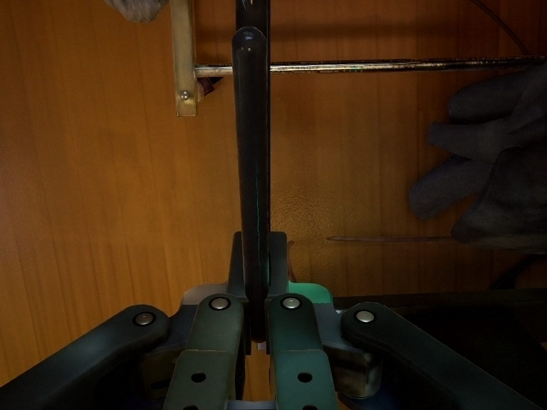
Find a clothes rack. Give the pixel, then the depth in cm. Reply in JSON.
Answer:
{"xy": [522, 62], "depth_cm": 70.7}

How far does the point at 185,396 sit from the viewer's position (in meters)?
0.11

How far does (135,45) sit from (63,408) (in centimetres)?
76.2

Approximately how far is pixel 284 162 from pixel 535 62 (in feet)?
1.18

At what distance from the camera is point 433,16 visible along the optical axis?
31.65 inches

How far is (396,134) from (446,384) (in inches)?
29.72

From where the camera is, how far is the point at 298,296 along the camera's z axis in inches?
5.86

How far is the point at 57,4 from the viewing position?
80.4 centimetres

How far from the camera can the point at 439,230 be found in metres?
0.89

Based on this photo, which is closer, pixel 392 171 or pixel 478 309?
pixel 478 309

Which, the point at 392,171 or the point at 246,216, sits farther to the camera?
the point at 392,171

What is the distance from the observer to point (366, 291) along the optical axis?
914 mm

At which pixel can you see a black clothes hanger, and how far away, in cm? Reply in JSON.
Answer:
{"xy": [249, 25], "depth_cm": 11.5}

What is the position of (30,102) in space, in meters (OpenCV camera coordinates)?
(-0.356, -0.151, 0.840)

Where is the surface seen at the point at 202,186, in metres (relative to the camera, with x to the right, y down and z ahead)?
(-0.108, -0.028, 0.871)

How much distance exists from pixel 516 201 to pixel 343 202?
1.139 feet

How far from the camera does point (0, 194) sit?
2.879 ft

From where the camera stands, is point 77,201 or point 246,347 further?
point 77,201

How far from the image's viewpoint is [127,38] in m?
0.81
